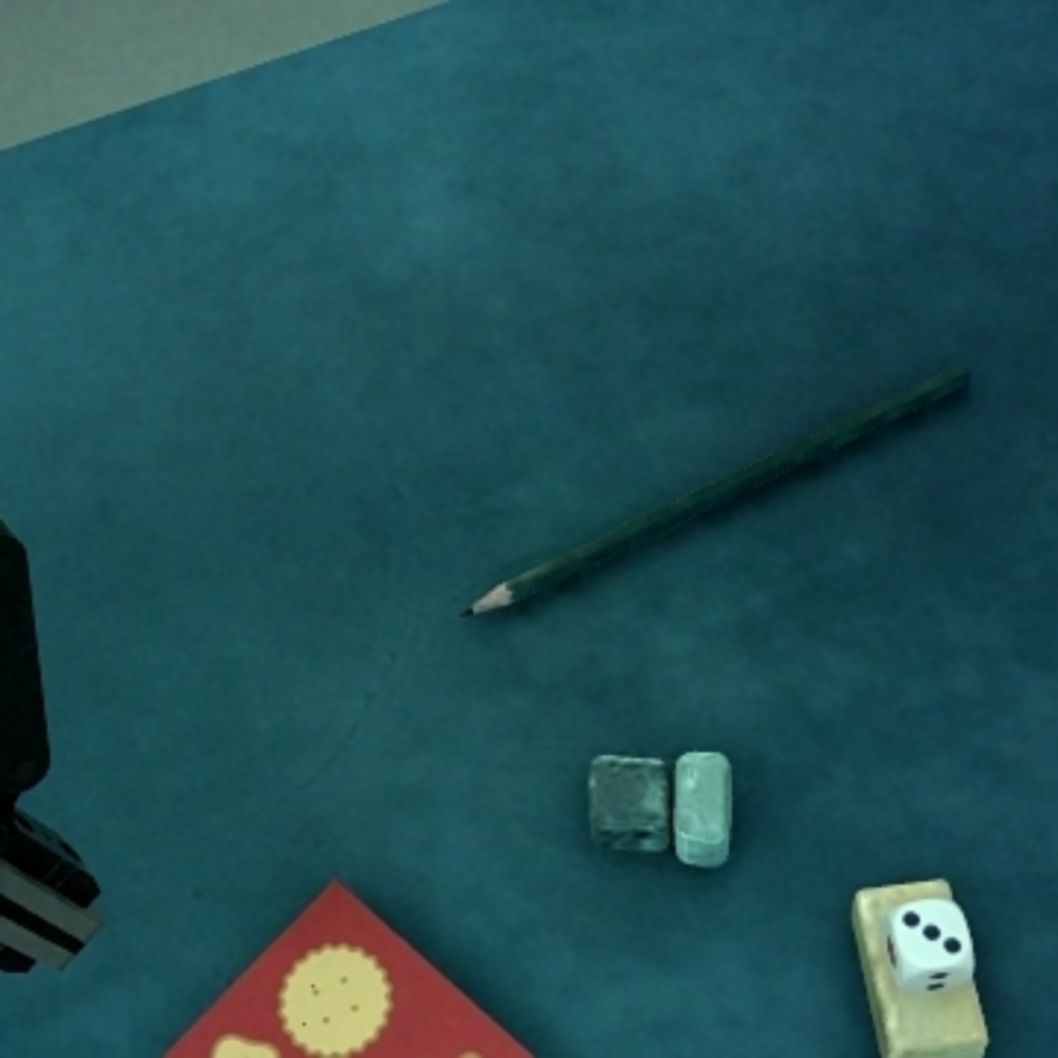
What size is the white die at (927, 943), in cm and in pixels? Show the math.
True span ≈ 2.2 cm
Endpoints: (917, 899), (939, 990)
Span in pixels = √((939 − 917)² + (990 − 899)²) = 94 px
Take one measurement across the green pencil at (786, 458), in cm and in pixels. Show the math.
True span ≈ 17.4 cm
Endpoints: (458, 616), (966, 373)
Span in pixels = √((966 − 458)² + (616 − 373)²) = 563 px
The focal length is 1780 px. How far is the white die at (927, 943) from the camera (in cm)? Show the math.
Distance from the camera = focal length × true span ÷ span in pixels = 1780 × 2.2 ÷ 94 = 41.7 cm
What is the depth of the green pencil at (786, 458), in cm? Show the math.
Distance from the camera = focal length × true span ÷ span in pixels = 1780 × 17.4 ÷ 563 = 55.0 cm
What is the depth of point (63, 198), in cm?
64.9
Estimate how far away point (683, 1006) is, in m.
0.455
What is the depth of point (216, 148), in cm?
65.4
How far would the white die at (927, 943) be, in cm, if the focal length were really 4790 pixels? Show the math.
Distance from the camera = focal length × true span ÷ span in pixels = 4790 × 2.2 ÷ 94 = 112.1 cm
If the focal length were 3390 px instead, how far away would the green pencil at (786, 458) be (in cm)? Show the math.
Distance from the camera = focal length × true span ÷ span in pixels = 3390 × 17.4 ÷ 563 = 104.8 cm
